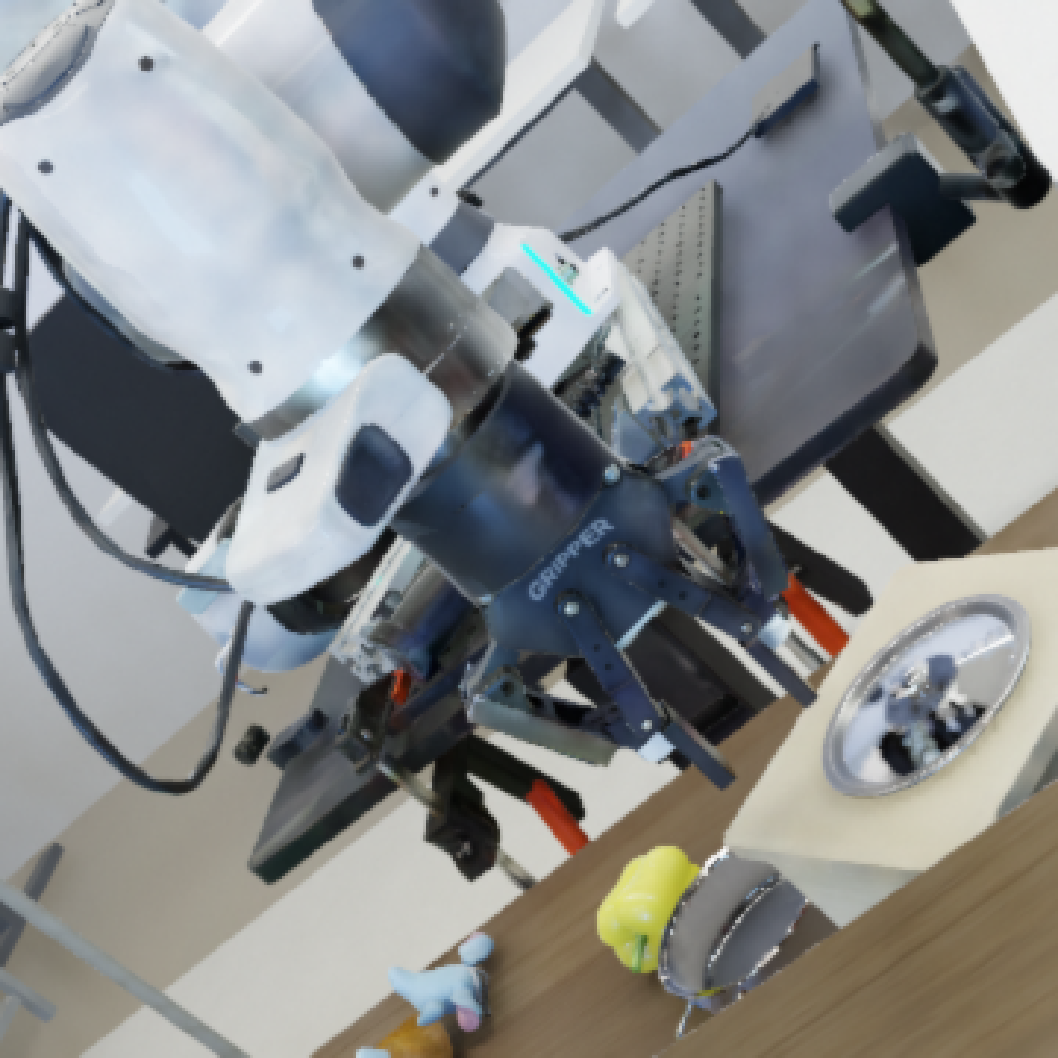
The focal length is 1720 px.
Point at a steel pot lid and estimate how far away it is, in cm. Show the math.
Location: (918, 680)
Endpoints: (834, 787), (1019, 602)
Apparent size = sqrt((1019 - 834)^2 + (787 - 602)^2) = 262 px
Actual size: about 9.8 cm
Distance = focal length * actual size / apparent size = 1720 * 9.8 / 262 = 64.3 cm
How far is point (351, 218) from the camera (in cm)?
56.1
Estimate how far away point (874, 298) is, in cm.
109.5
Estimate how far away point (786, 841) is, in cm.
64.9
